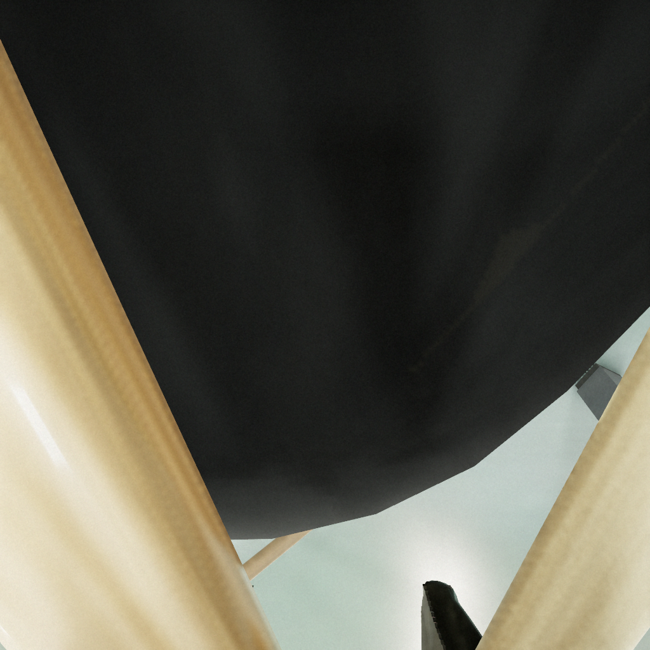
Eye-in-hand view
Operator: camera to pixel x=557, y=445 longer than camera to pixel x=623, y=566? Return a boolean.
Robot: True
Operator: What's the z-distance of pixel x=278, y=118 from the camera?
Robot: 3.0 inches.
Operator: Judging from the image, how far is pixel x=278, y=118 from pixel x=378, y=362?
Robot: 2.0 inches.
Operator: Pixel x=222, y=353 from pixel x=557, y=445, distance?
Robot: 27.6 inches.
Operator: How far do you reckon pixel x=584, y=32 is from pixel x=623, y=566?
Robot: 2.9 inches.
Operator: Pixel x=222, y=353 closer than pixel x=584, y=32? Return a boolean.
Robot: False
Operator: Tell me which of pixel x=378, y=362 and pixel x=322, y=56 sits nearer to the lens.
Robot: Pixel x=322, y=56.
